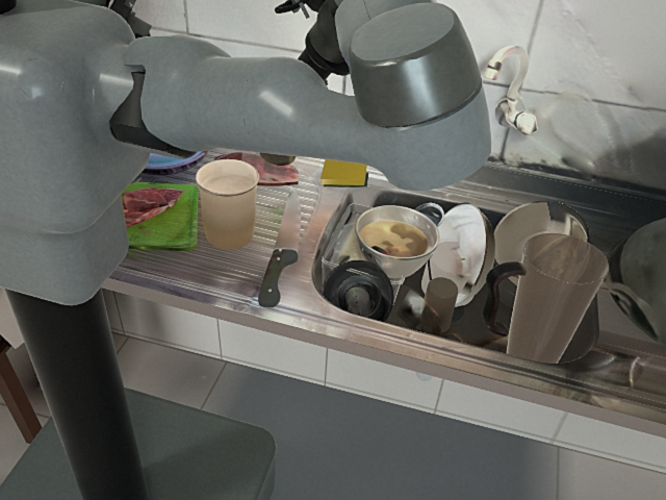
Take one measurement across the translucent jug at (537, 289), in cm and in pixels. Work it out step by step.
Actual span ≈ 23.4 cm
Edges: (506, 348), (568, 235)
Span in pixels = sqrt((568 - 506)^2 + (348 - 235)^2) = 129 px
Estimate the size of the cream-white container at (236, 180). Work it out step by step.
Actual span ≈ 16.3 cm
Edges: (227, 159), (227, 248)
Span in pixels = 248 - 159 = 89 px
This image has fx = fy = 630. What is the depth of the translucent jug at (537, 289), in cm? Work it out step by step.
Distance = focal length * actual span / span in pixels = 630 * 23.4 / 129 = 114.3 cm
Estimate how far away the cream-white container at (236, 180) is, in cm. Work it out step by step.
Distance = focal length * actual span / span in pixels = 630 * 16.3 / 89 = 115.4 cm
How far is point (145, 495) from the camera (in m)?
1.38
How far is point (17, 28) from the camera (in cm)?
65.1
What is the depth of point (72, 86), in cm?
63.8
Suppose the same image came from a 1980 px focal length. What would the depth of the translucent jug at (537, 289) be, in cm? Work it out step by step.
Distance = focal length * actual span / span in pixels = 1980 * 23.4 / 129 = 359.2 cm
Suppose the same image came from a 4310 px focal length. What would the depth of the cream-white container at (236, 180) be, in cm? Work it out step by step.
Distance = focal length * actual span / span in pixels = 4310 * 16.3 / 89 = 789.4 cm
